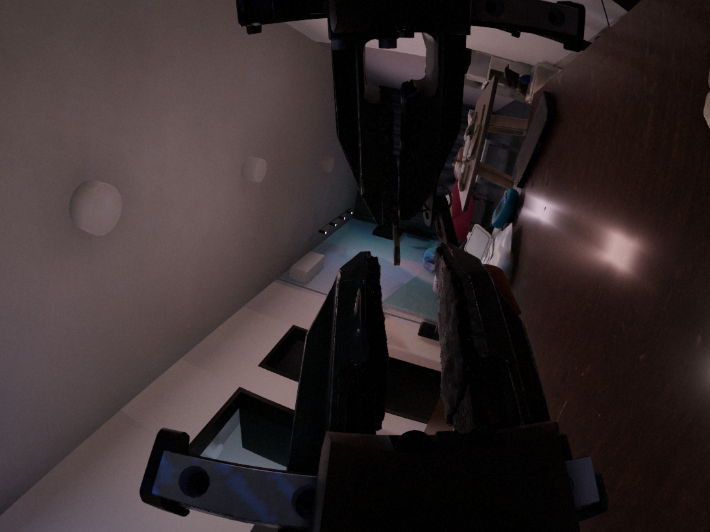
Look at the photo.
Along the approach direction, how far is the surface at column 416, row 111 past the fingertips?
1.4cm
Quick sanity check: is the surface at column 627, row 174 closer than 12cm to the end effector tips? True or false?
false
